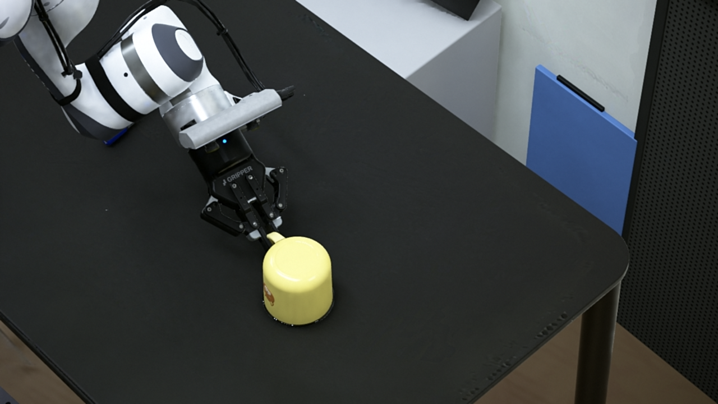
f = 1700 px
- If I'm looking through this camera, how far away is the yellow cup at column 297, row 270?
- 2.17 m.
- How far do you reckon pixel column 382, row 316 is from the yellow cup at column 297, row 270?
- 0.14 m.
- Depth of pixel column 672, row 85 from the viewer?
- 2.69 m.
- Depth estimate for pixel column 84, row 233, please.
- 2.33 m.
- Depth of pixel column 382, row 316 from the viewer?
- 2.24 m.
